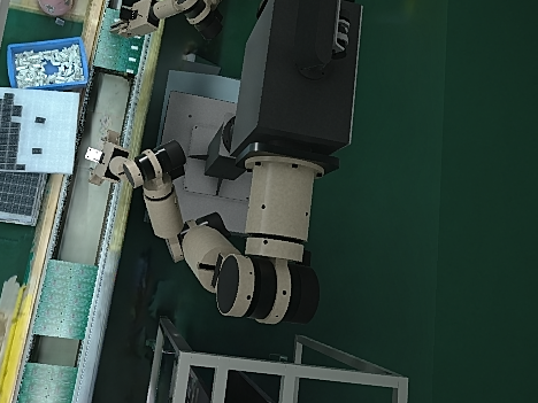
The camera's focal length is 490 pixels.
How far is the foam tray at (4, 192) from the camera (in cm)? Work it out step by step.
Physical size ≈ 11.6 cm
Edge pixels: (0, 219), (7, 172)
Size in the image = √((7 - 0)² + (219 - 172)²) = 48 px
Depth = focal length · physical size / size in the image = 490 · 11.6 / 48 = 118.4 cm
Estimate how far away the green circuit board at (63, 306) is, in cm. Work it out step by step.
Physical size ≈ 18.2 cm
Edge pixels: (58, 336), (72, 263)
Size in the image = √((72 - 58)² + (336 - 263)²) = 74 px
Depth = focal length · physical size / size in the image = 490 · 18.2 / 74 = 120.5 cm
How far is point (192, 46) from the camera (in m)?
2.268
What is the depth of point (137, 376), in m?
1.939
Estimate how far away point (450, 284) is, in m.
2.266
